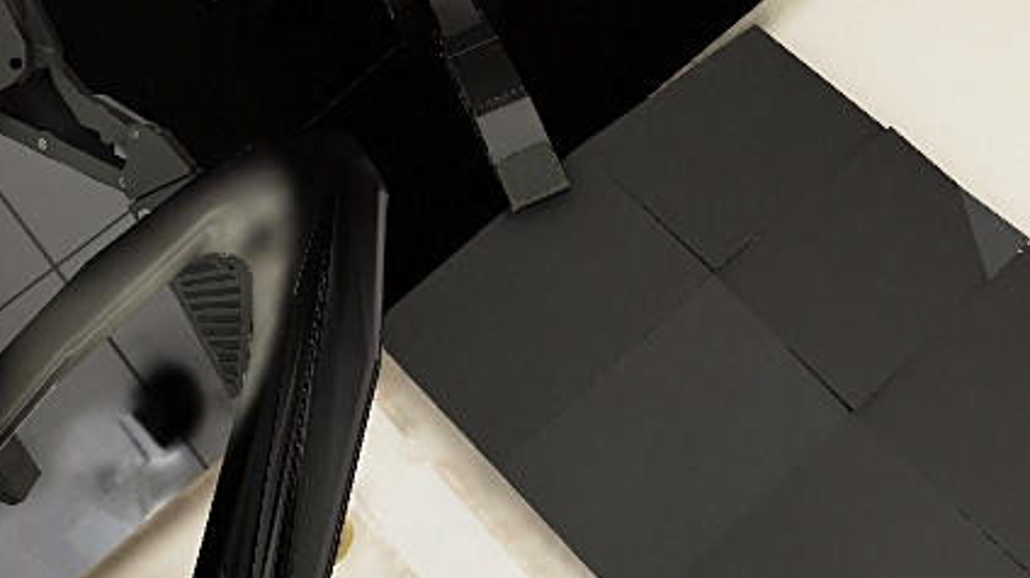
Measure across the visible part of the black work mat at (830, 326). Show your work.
Real size ≈ 24.5 cm
Endpoints: (594, 575), (963, 187)
Apparent size = √((963 - 594)² + (575 - 187)²) = 535 px
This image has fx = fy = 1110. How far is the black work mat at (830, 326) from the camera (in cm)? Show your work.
Distance = focal length × real size / apparent size = 1110 × 24.5 / 535 = 50.8 cm
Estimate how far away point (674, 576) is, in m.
0.453
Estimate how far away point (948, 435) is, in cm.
46.0
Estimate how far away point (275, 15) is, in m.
1.226
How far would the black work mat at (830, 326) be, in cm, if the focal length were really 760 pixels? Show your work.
Distance = focal length × real size / apparent size = 760 × 24.5 / 535 = 34.8 cm
